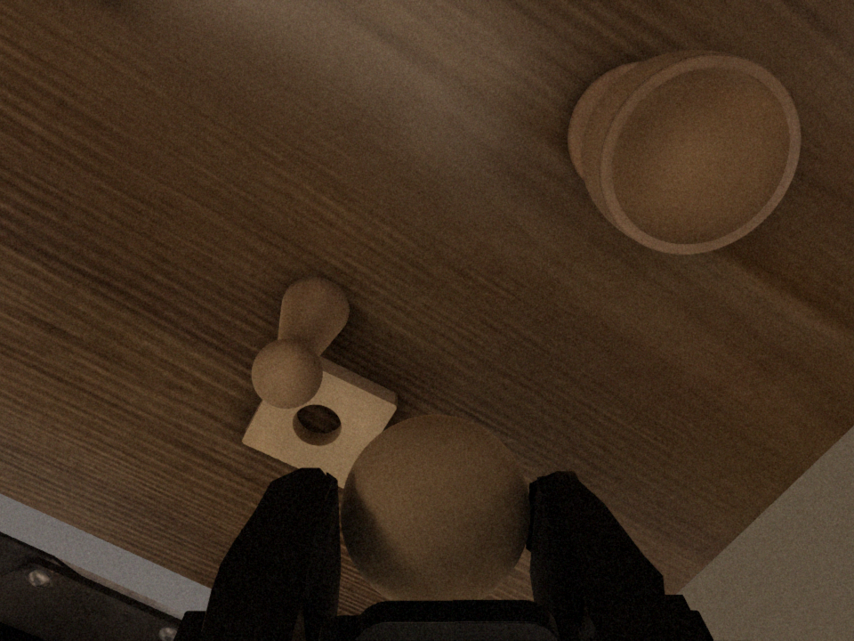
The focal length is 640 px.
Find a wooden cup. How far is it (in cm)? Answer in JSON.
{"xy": [735, 134], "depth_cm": 17.1}
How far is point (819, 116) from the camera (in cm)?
20.3
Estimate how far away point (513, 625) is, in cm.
6.7
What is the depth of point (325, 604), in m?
0.11
